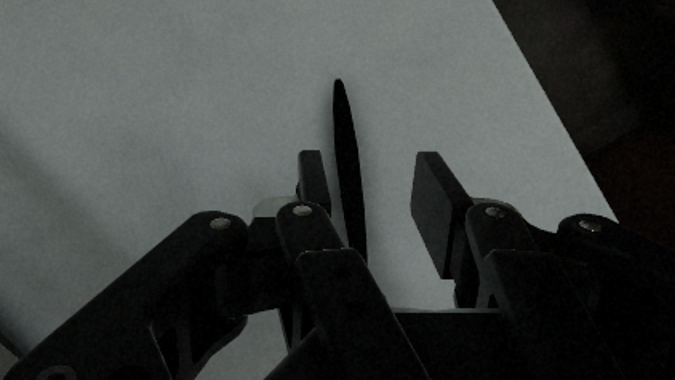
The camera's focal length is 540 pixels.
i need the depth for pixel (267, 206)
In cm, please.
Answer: That's 13.7 centimeters.
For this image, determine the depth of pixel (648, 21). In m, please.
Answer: I'd say 1.118 meters.
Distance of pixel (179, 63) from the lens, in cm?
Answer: I'd say 21.2 centimeters.
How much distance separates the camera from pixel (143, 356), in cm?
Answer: Depth: 8.1 centimeters.
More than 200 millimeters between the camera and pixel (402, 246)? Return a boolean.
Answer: true
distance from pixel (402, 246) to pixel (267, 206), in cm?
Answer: My estimate is 13.6 centimeters.
